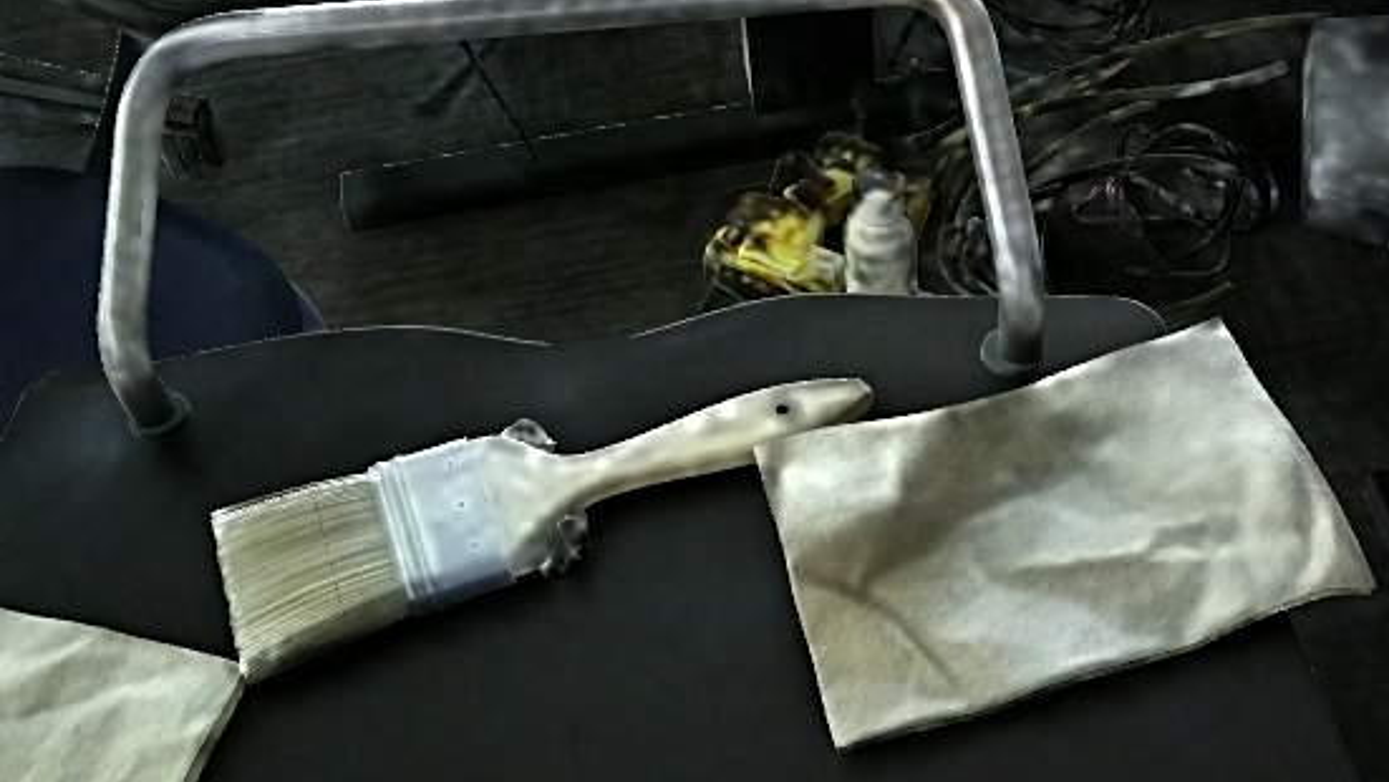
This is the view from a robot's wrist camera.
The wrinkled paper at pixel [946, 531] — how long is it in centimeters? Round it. 16 cm
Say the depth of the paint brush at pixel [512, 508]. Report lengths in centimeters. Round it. 56 cm
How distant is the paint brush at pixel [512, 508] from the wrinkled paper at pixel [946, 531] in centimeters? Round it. 13 cm
